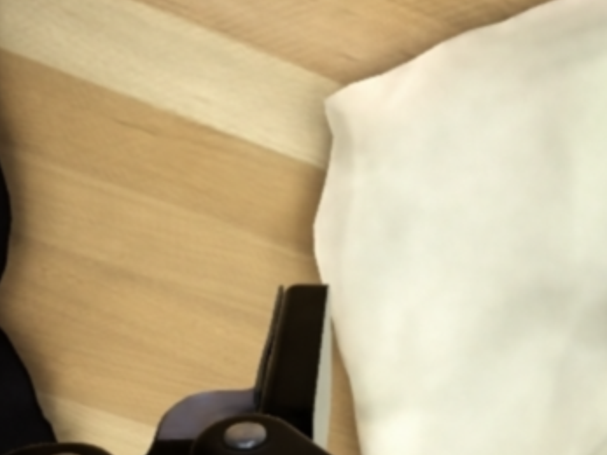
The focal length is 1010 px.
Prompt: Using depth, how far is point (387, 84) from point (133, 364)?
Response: 5.0 in

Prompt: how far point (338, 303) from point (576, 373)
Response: 2.8 in

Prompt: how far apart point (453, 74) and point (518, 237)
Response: 1.9 in

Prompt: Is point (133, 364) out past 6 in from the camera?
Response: yes

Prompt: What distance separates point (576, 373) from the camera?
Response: 11.2 in

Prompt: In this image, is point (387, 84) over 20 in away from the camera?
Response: no

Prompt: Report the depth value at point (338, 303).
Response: 11.6 in

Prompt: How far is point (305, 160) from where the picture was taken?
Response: 11.5 in

